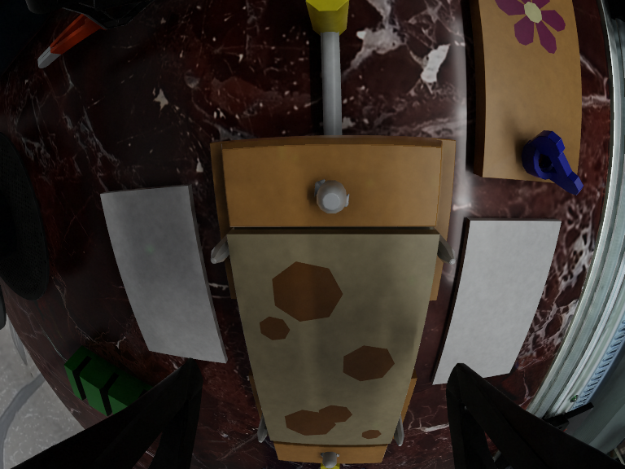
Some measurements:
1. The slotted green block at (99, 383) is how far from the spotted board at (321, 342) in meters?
0.262 m
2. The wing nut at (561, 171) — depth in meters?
0.108 m
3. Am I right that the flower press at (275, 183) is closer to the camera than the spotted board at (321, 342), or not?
Yes
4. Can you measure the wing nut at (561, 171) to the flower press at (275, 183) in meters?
0.139 m
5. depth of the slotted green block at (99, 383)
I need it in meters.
0.214 m
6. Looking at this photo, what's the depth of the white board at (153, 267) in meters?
0.182 m
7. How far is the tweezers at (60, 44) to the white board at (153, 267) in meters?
0.160 m
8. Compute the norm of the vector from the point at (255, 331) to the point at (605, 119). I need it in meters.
0.262 m
